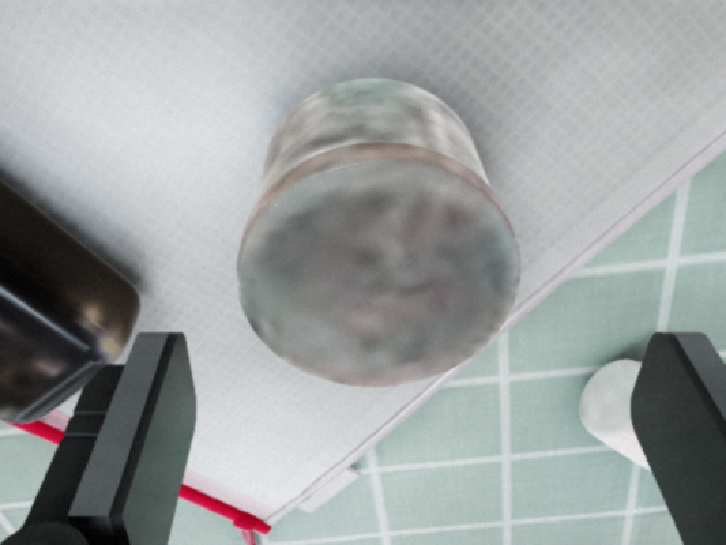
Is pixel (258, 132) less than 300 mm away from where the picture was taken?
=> Yes.
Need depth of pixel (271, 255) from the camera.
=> 135 mm.
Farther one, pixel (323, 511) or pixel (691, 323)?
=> Pixel (323, 511).
